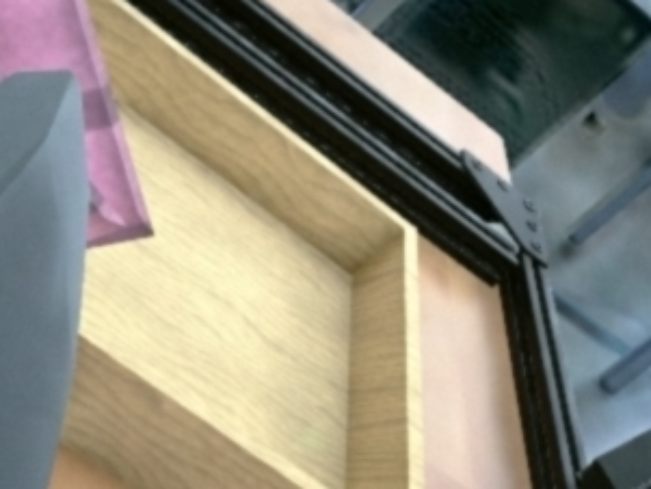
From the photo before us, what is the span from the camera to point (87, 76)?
254 mm

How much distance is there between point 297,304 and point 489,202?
0.215 metres

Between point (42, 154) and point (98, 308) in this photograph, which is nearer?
point (42, 154)

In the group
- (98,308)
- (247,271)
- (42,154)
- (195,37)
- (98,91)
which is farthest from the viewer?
(195,37)

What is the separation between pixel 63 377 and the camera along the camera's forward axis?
0.100 meters

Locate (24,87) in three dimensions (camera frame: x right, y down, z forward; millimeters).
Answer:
(-20, -10, 102)

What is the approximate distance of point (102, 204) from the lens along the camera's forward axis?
0.261 meters

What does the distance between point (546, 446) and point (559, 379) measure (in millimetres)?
49

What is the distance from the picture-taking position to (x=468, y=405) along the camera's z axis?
28.58 inches

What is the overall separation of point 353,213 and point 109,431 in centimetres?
22.6

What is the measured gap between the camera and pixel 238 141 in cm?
68.1

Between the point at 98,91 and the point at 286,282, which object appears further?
the point at 286,282

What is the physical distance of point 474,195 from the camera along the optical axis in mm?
873

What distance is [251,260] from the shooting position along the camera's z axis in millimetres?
662

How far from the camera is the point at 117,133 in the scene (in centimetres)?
26.0

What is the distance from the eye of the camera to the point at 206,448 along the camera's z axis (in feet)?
1.656

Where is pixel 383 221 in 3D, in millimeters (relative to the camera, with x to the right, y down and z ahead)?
(26, -10, 702)

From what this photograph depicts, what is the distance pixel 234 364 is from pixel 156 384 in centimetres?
10.9

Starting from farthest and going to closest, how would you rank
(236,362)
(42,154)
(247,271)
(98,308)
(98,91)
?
1. (247,271)
2. (236,362)
3. (98,308)
4. (98,91)
5. (42,154)

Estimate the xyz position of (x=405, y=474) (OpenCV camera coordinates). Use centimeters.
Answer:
(2.9, 8.3, 56.8)
